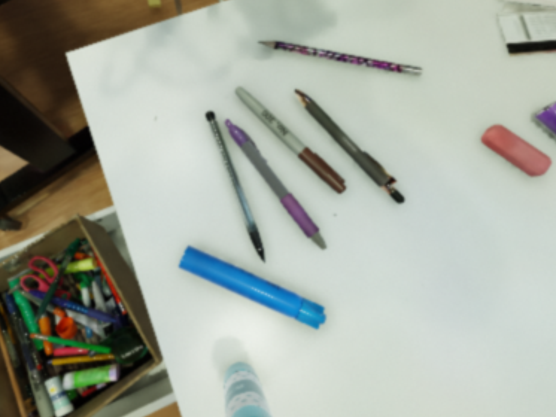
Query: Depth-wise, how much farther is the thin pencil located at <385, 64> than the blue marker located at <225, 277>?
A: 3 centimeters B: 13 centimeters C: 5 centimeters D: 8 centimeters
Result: D
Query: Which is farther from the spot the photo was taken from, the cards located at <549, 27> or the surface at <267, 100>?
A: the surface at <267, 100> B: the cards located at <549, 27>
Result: B
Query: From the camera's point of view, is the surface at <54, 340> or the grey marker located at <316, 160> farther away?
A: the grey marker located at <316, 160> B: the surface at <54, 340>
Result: B
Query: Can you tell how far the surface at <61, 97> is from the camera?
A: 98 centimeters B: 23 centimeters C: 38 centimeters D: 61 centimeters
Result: A
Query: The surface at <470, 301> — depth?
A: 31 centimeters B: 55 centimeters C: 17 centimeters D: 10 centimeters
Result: A
